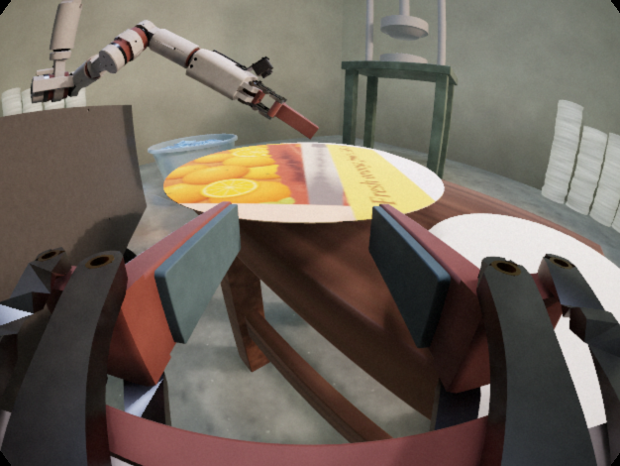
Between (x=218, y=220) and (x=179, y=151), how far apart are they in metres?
0.890

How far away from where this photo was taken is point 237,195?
128 millimetres

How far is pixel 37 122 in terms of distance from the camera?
0.104m

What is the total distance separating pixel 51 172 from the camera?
0.131 meters

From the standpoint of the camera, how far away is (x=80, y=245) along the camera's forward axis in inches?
6.95

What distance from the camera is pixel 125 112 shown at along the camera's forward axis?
309mm

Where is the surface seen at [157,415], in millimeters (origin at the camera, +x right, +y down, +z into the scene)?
(-29, 35, 35)

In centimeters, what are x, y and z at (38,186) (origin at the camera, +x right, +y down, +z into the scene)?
(-19.8, -3.4, 11.4)

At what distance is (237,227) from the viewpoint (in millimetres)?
101

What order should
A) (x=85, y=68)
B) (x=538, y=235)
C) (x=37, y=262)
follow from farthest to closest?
(x=85, y=68)
(x=538, y=235)
(x=37, y=262)

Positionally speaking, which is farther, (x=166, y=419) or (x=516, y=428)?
(x=166, y=419)

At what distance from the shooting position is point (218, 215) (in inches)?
3.34

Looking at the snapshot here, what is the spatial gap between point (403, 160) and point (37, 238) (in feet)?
0.999

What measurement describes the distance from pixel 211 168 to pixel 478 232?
7.52 inches

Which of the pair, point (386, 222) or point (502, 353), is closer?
point (502, 353)

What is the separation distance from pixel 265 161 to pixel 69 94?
650 millimetres

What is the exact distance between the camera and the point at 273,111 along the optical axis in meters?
0.324

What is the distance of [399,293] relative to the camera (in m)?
0.068

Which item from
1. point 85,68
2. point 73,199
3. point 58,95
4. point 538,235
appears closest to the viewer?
point 538,235

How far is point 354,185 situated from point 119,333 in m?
0.132

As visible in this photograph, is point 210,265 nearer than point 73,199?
Yes

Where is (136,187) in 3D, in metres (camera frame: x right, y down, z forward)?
(-0.293, -0.076, 0.369)

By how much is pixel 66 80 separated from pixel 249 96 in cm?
49.8
